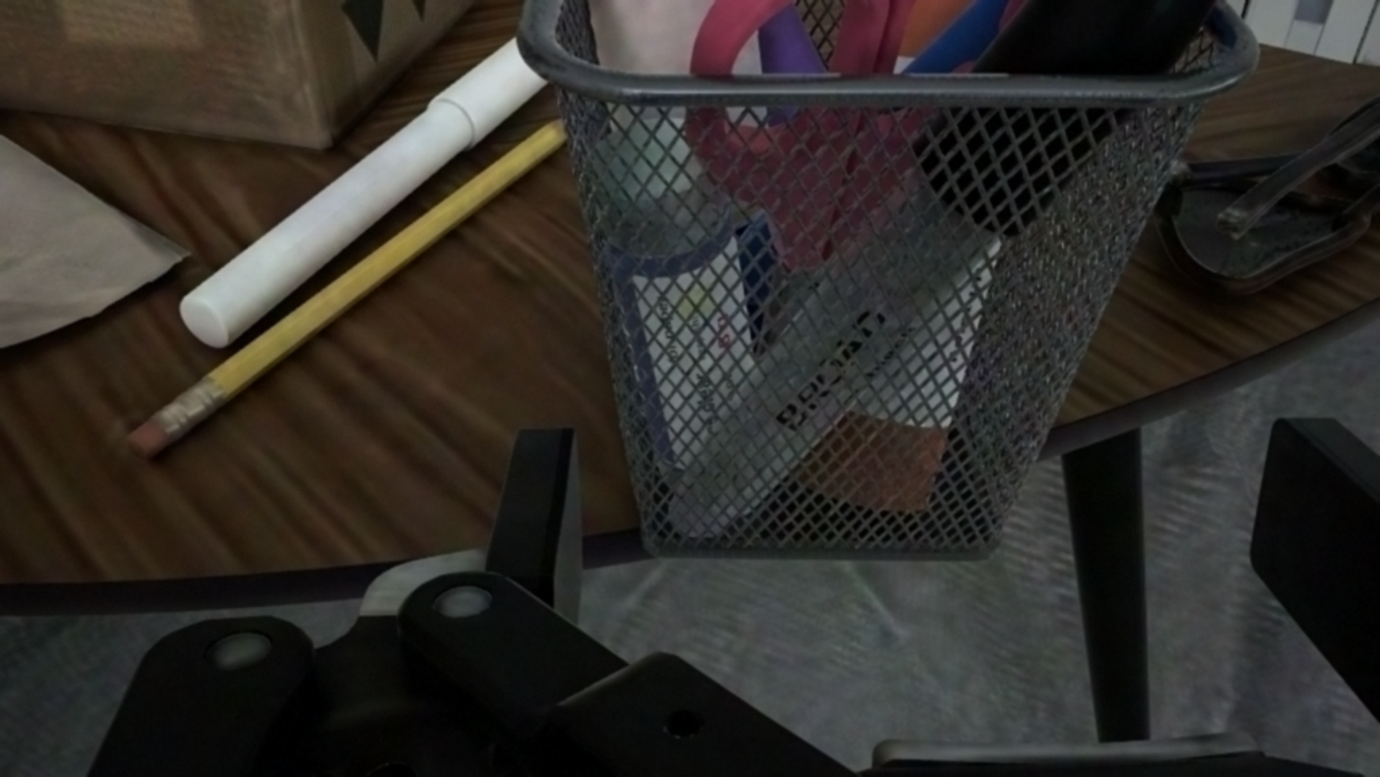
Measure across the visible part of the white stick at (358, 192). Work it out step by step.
True size ~ 1.4 cm
Endpoints: (344, 174), (379, 218)
Size in pixels = sqrt((379 - 344)**2 + (218 - 174)**2) = 56 px
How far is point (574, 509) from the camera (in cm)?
14.7
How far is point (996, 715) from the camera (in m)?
0.75
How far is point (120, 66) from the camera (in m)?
0.35
